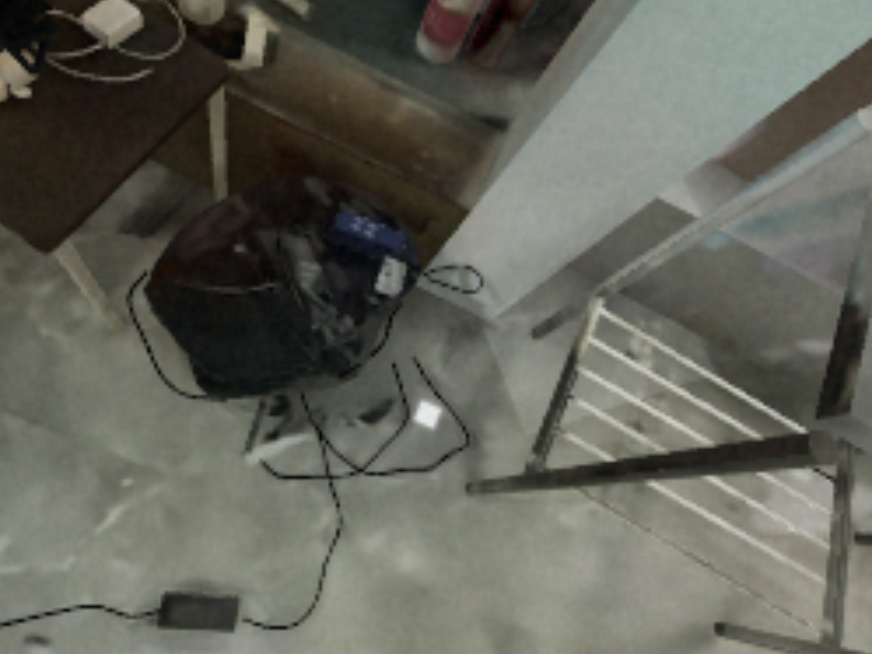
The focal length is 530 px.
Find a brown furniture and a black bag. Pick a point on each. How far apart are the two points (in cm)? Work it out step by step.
Brown furniture: at (29, 141), depth ≈ 69.7 cm
Black bag: at (222, 302), depth ≈ 87.1 cm
Offset across the image ≈ 28.2 cm
Depth offset = 87.1 − 69.7 = 17.4 cm
Distance = √(offset across the image² + depth offset²) = √(28.2² + 17.4²) = 33.1 cm
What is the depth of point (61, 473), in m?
0.98
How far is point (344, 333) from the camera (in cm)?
88.7
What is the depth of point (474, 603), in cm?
108.5
